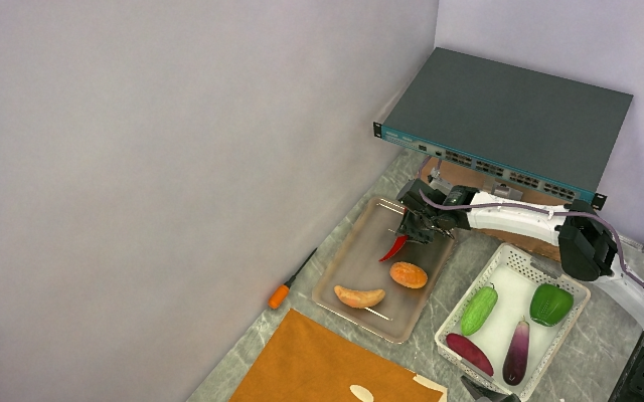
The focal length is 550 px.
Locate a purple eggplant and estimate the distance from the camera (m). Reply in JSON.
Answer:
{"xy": [511, 367], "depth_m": 1.133}

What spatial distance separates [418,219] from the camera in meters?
1.223

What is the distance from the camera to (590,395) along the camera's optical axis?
1.130 m

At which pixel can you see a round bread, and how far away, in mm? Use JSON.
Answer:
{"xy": [412, 272], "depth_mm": 1272}

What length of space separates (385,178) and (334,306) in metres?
0.392

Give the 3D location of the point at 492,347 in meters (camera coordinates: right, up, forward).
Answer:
(0.373, -0.320, 1.198)

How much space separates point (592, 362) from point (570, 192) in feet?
1.299

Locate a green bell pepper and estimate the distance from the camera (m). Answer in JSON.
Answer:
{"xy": [549, 298], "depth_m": 1.178}

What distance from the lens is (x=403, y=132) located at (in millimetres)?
1169

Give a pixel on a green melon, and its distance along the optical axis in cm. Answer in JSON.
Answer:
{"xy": [480, 303], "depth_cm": 120.6}

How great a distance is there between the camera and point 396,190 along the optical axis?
1.454 metres

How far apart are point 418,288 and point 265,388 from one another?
415 mm

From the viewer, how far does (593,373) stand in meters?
1.154

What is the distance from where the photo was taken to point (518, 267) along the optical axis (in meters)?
1.276

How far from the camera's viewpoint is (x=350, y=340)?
1235 mm

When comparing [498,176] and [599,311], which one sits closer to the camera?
[498,176]

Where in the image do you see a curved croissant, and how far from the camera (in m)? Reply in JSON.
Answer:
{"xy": [360, 302], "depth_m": 1.248}

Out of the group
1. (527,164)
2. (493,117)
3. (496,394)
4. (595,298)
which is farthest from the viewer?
(595,298)

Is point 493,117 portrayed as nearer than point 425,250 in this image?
Yes

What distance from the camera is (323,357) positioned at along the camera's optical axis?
121.2 centimetres

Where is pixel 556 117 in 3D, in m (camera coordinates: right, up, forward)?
(0.487, 0.174, 1.137)

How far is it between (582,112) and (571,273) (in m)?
0.352
